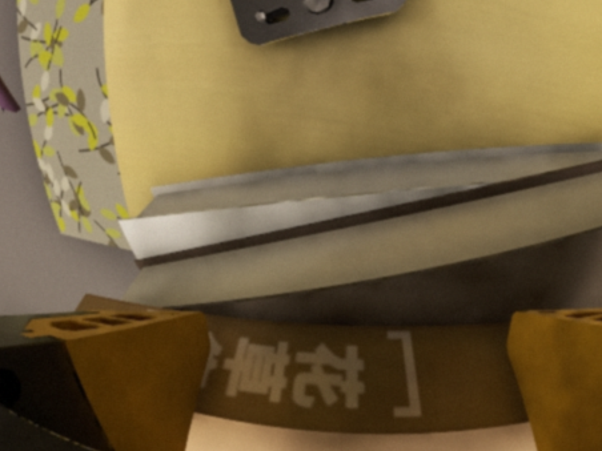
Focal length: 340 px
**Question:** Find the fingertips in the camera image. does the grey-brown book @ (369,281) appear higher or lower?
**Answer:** higher

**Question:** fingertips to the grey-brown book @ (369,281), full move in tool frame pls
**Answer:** right 0.3 cm / up 1.7 cm / forward 0.7 cm

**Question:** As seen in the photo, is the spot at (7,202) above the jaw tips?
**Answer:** yes

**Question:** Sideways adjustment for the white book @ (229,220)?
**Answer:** left 5.6 cm

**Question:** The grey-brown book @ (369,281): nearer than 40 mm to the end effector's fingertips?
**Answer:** yes

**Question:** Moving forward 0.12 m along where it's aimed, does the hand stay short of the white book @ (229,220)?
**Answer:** no

